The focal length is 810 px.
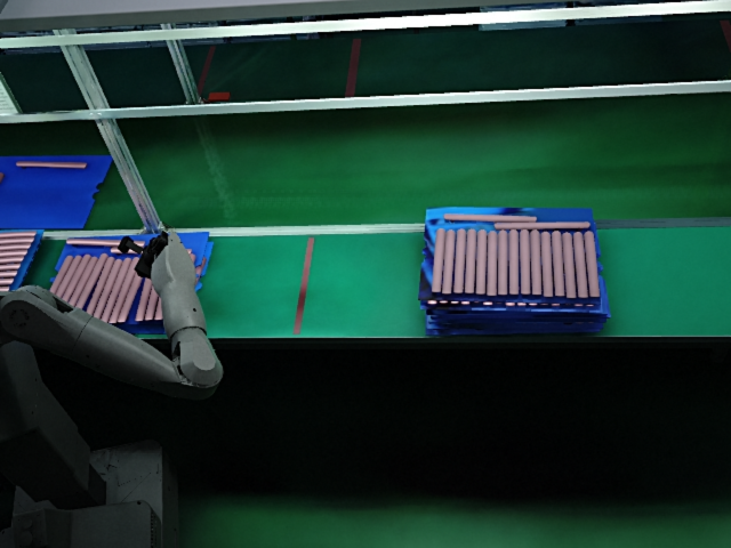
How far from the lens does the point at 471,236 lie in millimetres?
2354

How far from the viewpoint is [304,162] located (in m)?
2.860

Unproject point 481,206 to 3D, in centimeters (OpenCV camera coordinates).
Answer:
(37.8, -22.1, 263.7)

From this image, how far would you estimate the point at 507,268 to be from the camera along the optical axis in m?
2.263

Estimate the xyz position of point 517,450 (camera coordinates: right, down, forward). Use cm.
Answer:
(54.4, 62.9, 288.8)

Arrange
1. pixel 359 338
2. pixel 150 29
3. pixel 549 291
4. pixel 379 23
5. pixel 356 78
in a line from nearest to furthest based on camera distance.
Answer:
pixel 379 23 → pixel 549 291 → pixel 359 338 → pixel 356 78 → pixel 150 29

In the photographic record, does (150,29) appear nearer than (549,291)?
No

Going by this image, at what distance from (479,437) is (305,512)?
0.674 metres

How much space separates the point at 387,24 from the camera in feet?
6.514

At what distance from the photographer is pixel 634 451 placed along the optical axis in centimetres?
283.9

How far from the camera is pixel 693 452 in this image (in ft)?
9.230

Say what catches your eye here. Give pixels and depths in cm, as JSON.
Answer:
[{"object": "pink strips", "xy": [529, 243], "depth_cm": 232.0}, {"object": "blue board", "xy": [433, 218], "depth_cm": 243.8}]

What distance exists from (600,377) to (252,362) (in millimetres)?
1350

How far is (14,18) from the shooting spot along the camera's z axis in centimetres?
176.1

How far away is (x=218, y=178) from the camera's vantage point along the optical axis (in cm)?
285.4

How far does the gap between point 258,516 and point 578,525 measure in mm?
1091

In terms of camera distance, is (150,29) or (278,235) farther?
(150,29)

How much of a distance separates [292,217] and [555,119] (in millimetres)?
998
